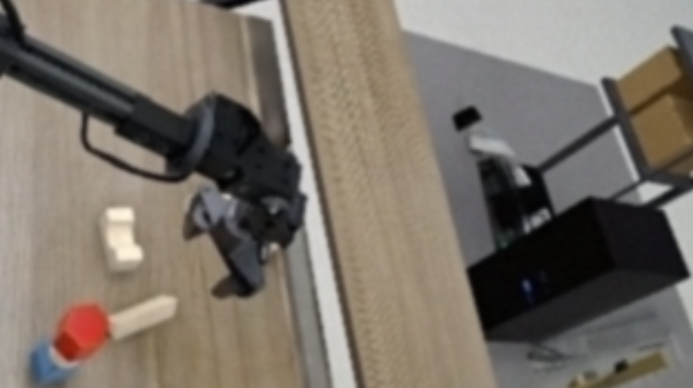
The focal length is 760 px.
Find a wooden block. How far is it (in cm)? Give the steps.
Pixel: (116, 226)
Endpoints: (113, 210), (127, 269)
Size in pixels = sqrt((127 - 113)^2 + (269 - 210)^2) = 61 px
Real size ≈ 6.5 cm
Distance = focal length * real size / size in pixels = 760 * 6.5 / 61 = 81.0 cm
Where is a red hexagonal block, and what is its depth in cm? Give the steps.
Pixel: (83, 340)
Endpoints: (61, 354), (100, 309)
Size in pixels = sqrt((100 - 61)^2 + (354 - 309)^2) = 60 px
Real size ≈ 5.0 cm
Distance = focal length * real size / size in pixels = 760 * 5.0 / 60 = 63.3 cm
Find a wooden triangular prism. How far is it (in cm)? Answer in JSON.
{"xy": [130, 317], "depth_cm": 77.3}
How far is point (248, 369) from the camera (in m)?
0.840
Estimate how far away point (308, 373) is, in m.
0.875
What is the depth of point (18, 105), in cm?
84.8
